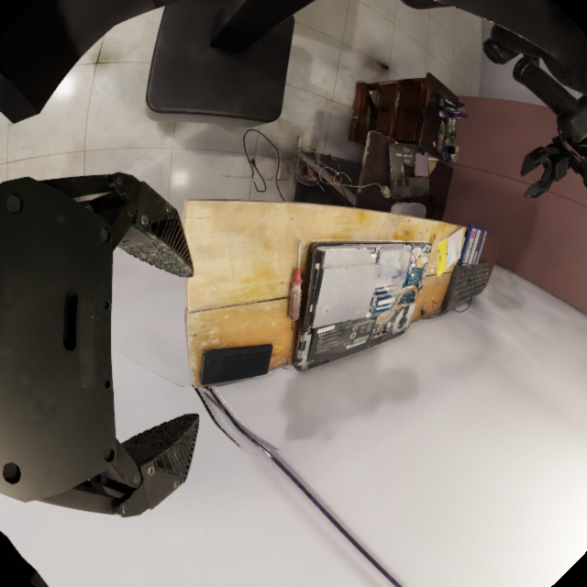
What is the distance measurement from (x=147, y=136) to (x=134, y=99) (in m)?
0.207

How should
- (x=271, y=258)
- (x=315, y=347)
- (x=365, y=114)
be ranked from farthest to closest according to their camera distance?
(x=365, y=114), (x=315, y=347), (x=271, y=258)

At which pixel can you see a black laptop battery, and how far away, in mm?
(324, 337), 450 mm

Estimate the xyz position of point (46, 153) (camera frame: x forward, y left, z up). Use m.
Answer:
(0.750, 1.151, 0.651)

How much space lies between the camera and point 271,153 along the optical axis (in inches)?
53.42

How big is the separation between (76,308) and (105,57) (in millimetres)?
1496

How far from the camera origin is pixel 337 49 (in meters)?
1.174

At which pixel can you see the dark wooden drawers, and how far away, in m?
[430, 94], 1.002 m

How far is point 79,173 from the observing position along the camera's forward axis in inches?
35.30

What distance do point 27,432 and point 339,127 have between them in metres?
1.836

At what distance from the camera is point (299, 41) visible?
106.5 cm

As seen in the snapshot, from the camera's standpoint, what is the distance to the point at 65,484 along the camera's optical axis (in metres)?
0.038

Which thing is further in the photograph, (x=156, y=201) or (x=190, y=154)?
(x=190, y=154)

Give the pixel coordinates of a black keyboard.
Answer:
(480,271)

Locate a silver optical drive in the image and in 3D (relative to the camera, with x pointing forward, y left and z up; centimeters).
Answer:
(357, 275), at (42.6, -10.3, 2.9)

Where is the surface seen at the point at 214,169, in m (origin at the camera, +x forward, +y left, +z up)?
(1.249, 0.410, 0.642)

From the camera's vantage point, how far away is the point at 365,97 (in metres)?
1.345

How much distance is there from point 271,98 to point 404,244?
0.907 metres

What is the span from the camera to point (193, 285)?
12.25 inches

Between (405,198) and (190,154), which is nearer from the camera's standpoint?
(405,198)

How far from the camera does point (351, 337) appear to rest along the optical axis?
49.3 cm

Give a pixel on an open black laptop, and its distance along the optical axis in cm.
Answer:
(389,301), 51.2 cm
